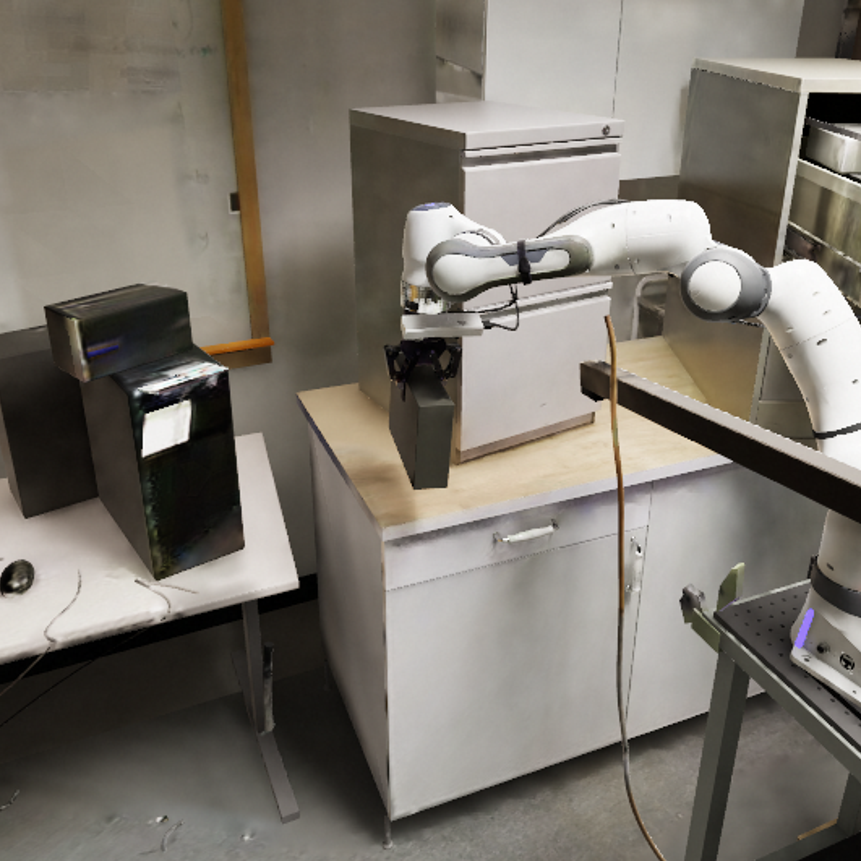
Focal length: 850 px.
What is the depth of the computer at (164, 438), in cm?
180.8
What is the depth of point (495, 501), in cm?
163.5
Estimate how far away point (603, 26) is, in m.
2.11
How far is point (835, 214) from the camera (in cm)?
145.3
